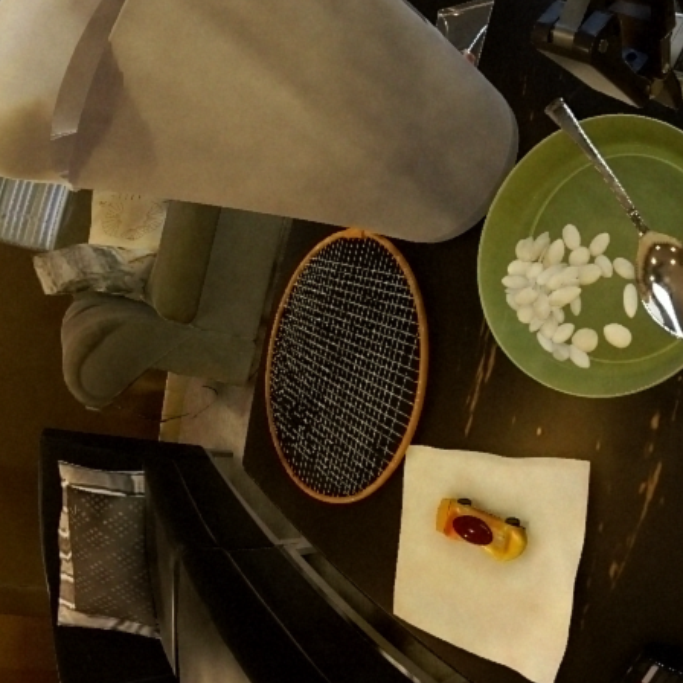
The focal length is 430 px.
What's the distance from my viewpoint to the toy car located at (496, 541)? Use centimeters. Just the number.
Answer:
25.8
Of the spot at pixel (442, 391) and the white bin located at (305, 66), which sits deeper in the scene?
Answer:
spot at pixel (442, 391)
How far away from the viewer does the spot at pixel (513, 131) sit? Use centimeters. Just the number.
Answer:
29.1
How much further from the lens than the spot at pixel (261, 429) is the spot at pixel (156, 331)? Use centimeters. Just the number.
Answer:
70.6
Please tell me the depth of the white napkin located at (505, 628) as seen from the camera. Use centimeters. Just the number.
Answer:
24.9
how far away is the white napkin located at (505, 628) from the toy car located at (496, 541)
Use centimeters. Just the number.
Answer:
7.5
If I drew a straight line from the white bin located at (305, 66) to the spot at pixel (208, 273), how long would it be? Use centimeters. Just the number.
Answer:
125.7
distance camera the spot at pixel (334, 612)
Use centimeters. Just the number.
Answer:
81.7
